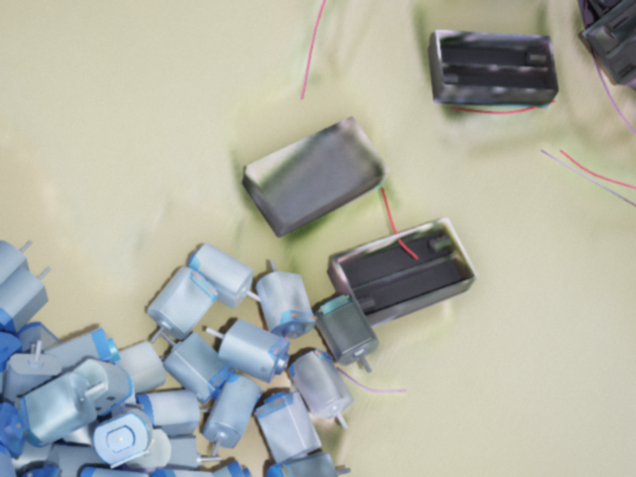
Measured point to point, the battery holder seen at 301,196 and the spot at pixel 529,321 are 117 mm apart.
Measured point to point, the spot at pixel 18,49 and the spot at pixel 583,134 are 271 mm apart.
Measured point to point, the spot at pixel 222,214 and the spot at pixel 271,315 are 68 mm apart.
Measured point to point, the spot at pixel 285,142 and the spot at pixel 115,436 are 206 mm apart.
